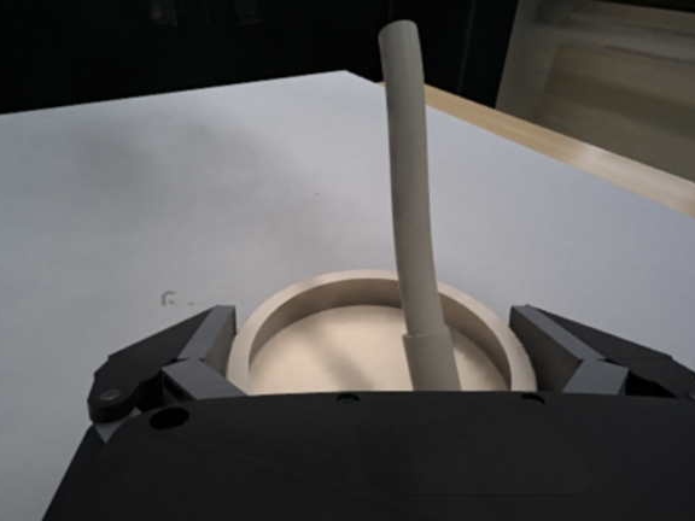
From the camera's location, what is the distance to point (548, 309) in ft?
0.70

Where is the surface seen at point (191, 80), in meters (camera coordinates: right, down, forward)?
(-0.480, -0.552, 1.321)

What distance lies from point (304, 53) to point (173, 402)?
1619 mm

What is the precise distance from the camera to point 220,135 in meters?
0.39

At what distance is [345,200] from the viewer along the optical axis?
29.5 cm

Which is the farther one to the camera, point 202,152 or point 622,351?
point 202,152

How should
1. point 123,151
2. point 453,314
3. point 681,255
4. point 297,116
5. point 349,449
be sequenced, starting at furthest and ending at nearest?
point 297,116, point 123,151, point 681,255, point 453,314, point 349,449

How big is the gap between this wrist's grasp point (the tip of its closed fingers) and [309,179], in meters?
0.19

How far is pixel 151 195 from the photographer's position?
0.29 m

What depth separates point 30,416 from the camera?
0.508 feet

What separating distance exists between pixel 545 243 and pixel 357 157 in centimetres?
16.0

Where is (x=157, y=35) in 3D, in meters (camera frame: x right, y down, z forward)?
(-0.538, -0.636, 1.212)

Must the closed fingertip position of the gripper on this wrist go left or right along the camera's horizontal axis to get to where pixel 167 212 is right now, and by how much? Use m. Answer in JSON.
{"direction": "left", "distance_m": 0.123}

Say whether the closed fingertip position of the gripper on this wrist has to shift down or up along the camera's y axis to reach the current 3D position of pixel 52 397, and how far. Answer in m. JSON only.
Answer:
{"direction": "down", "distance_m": 0.029}

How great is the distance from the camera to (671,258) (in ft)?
0.82

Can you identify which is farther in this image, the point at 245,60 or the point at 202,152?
the point at 245,60

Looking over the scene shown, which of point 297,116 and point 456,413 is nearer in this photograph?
point 456,413

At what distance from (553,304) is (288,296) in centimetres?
13.6

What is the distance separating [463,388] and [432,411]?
84 mm

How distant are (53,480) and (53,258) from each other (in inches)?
5.44

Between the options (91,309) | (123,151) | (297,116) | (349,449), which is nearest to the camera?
(349,449)

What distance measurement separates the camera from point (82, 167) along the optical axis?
1.085 ft

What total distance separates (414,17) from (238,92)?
1.18 m

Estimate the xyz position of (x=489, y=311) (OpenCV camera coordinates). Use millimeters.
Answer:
(44, 16, 140)

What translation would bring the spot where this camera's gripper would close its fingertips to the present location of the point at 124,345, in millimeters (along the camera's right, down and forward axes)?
(-103, 13, 34)

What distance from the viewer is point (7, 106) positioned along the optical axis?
44.21 inches

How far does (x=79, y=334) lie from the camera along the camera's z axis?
188mm
